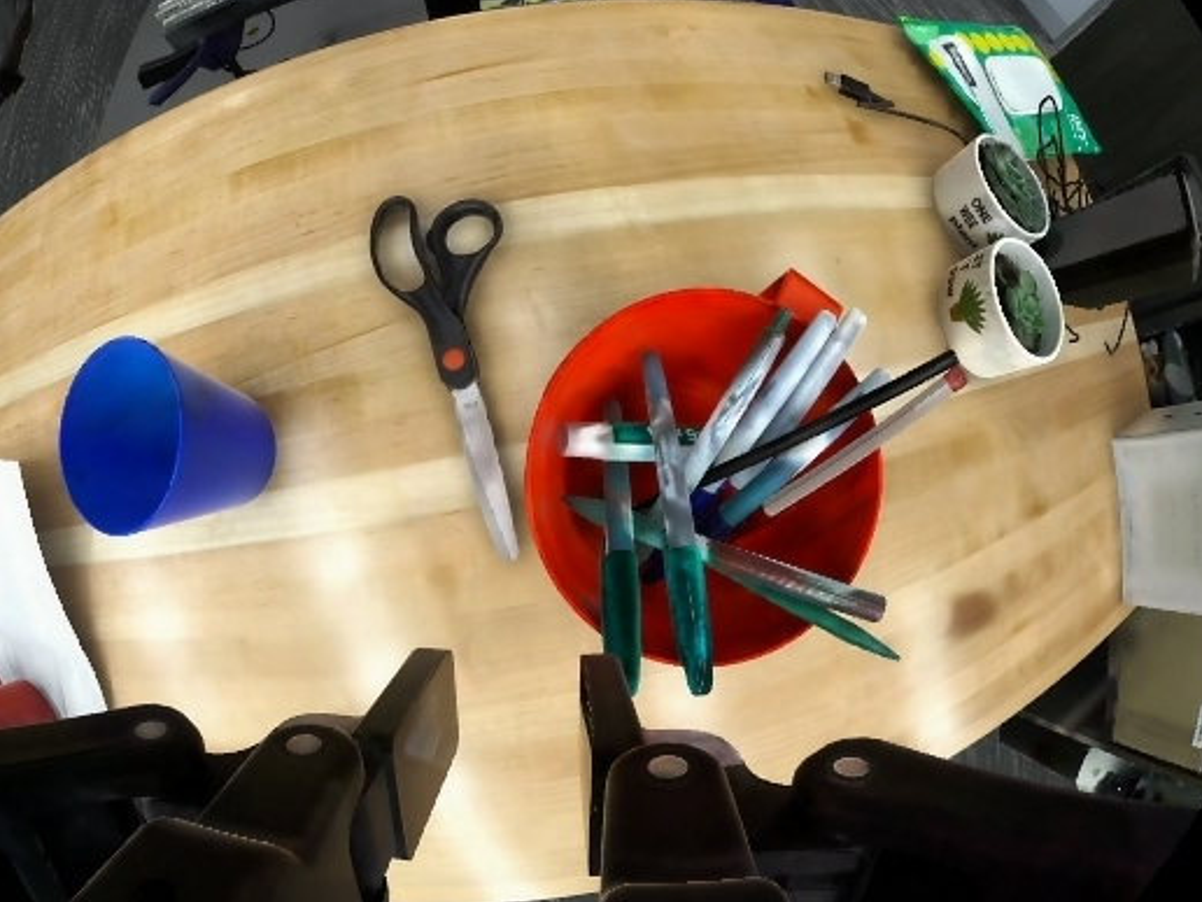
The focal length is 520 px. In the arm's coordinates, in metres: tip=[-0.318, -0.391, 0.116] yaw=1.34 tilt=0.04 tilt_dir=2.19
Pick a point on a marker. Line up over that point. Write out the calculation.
Marker: pixel (793, 369)
Where the gripper would land: (531, 563)
Offset right in the picture ≈ 0.098 m
Offset up in the picture ≈ 0.082 m
Picture right, in the arm's axes = (cos(yaw), sin(yaw)) = (cos(1.34), sin(1.34)) = (0.229, 0.973)
Picture up, in the arm's axes = (-sin(yaw), cos(yaw)) = (-0.973, 0.229)
Move = offset right × picture right + offset up × picture up = 0.098 × (0.229, 0.973) + 0.082 × (-0.973, 0.229) = (-0.057, 0.114) m
Goal = tip + move = (-0.318, -0.391) + (-0.057, 0.114) = (-0.375, -0.277) m
Distance to move = √((-0.057)² + 0.114²) = 0.127 m
Lined up before the move (within 0.02 m)? 0.127 ≥ 0.02, so no
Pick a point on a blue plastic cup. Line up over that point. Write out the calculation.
Blue plastic cup: pixel (145, 460)
Where the gripper would land: (531, 563)
Offset right in the picture ≈ -0.200 m
Offset up in the picture ≈ 0.044 m
Picture right, in the arm's axes = (cos(yaw), sin(yaw)) = (cos(1.34), sin(1.34)) = (0.229, 0.973)
Picture up, in the arm's axes = (-sin(yaw), cos(yaw)) = (-0.973, 0.229)
Move = offset right × picture right + offset up × picture up = -0.200 × (0.229, 0.973) + 0.044 × (-0.973, 0.229) = (-0.089, -0.185) m
Goal = tip + move = (-0.318, -0.391) + (-0.089, -0.185) = (-0.407, -0.576) m
Distance to move = √((-0.089)² + (-0.185)²) = 0.205 m
Lined up before the move (within 0.02 m)? 0.205 ≥ 0.02, so no
